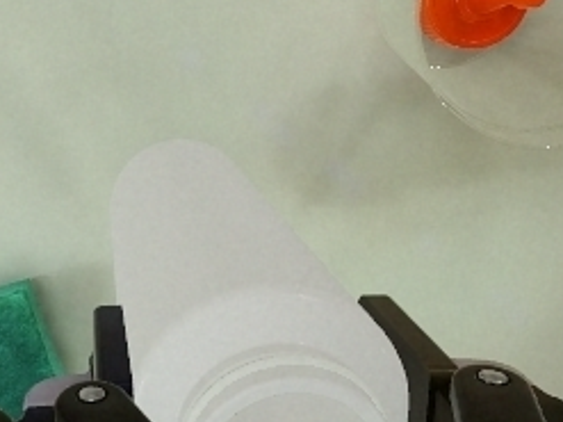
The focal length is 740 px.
Query: What is the distance between the camera and the orange cap seen at (479, 1), in millimeters? Number only.
Result: 295
Query: Checking: how far is pixel (327, 261) from my camera right now, in millimeters? Number only.
Result: 343
Query: i need the depth for pixel (395, 174)
I need it in millimeters. Number only.
Result: 338
Query: How far off is pixel (561, 334) from whoever took this picture, in millimeters? Number only.
Result: 380
Query: How far is pixel (94, 356) from where the picture was taken, in millimeters? Number only.
Result: 137
Query: Let me know the depth of pixel (363, 94). I need it in millimeters. Number only.
Result: 324
Query: Distance of pixel (561, 334) relative to the orange cap seen at (479, 1), in millimeters? Number only.
Result: 167
